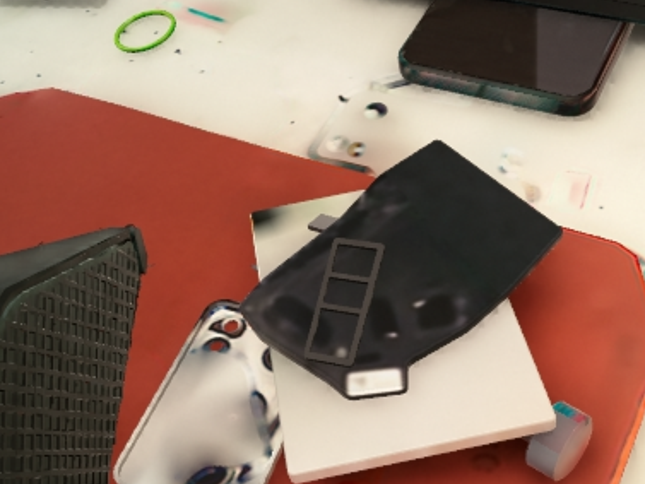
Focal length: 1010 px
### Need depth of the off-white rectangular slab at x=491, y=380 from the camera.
9.4 in

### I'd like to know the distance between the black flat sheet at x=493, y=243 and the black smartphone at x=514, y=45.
4.4 in

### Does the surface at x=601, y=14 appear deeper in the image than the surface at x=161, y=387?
yes

